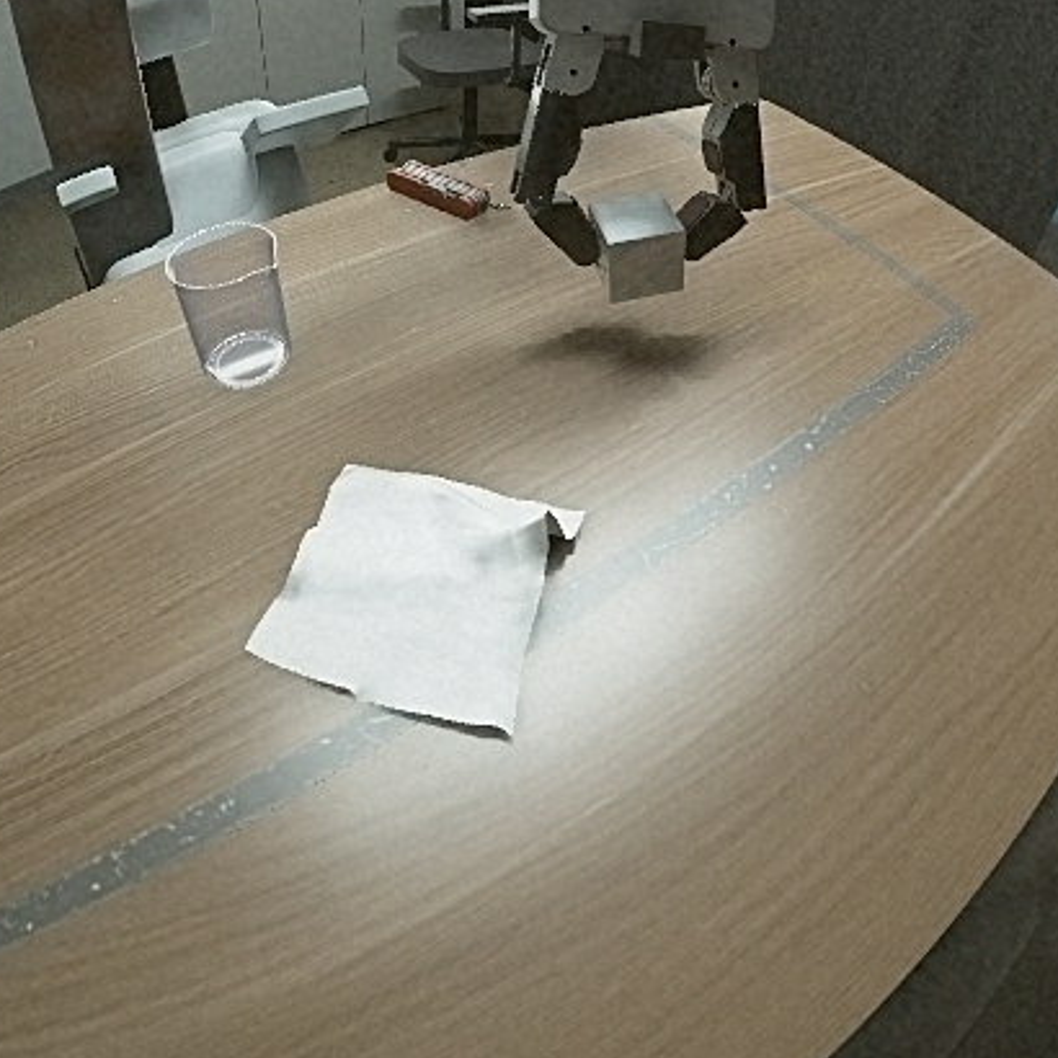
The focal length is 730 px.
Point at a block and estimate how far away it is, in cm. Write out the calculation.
Location: (630, 269)
Opposite edges: (631, 196), (647, 296)
Apparent span = √((647 - 631)² + (296 - 196)²) = 101 px
Physical span ≈ 7.1 cm
Distance = focal length × physical span / apparent span = 730 × 7.1 / 101 = 51.3 cm
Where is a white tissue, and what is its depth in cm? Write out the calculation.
Location: (416, 620)
Opposite edges: (299, 550), (531, 626)
Apparent span = √((531 - 299)² + (626 - 550)²) = 244 px
Physical span ≈ 13.1 cm
Distance = focal length × physical span / apparent span = 730 × 13.1 / 244 = 39.2 cm
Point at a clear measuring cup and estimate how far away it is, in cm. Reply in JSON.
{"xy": [236, 347], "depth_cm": 44.9}
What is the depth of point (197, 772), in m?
0.31
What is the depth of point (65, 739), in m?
0.31
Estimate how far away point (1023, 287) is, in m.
0.65
